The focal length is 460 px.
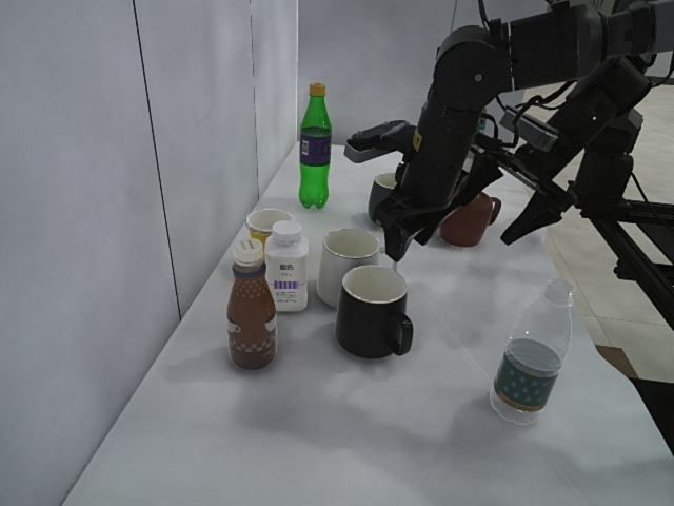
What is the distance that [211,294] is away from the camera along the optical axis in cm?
68.3

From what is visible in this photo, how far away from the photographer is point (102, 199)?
426 millimetres

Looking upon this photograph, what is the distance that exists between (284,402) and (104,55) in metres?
0.391

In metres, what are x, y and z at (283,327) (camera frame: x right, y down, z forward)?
(-0.073, 0.102, 0.631)

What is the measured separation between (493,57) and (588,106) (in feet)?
0.823

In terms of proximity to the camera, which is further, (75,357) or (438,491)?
(438,491)

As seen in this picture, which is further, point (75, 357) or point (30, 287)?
point (75, 357)

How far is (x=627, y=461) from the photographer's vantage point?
19.08 inches

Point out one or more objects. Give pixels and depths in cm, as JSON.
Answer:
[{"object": "black cup", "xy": [382, 327], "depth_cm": 56.0}, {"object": "green soda bottle", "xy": [321, 140], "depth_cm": 85.7}, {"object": "brown coffee bottle", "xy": [251, 295], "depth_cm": 50.7}, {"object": "clear water bottle", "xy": [532, 355], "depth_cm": 46.1}]

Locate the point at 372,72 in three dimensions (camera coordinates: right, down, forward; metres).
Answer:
(0.093, -0.476, 1.210)

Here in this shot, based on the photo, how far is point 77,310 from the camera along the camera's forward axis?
40.8 cm

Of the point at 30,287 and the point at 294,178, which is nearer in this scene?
the point at 30,287

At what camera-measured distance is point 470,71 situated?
1.259 feet

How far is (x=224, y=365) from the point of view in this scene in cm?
56.5

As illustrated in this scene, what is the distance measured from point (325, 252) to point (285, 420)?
0.237 metres

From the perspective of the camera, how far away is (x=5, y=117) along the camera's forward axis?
308 millimetres

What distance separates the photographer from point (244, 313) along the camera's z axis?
0.512 m

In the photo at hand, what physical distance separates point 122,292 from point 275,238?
0.663ft
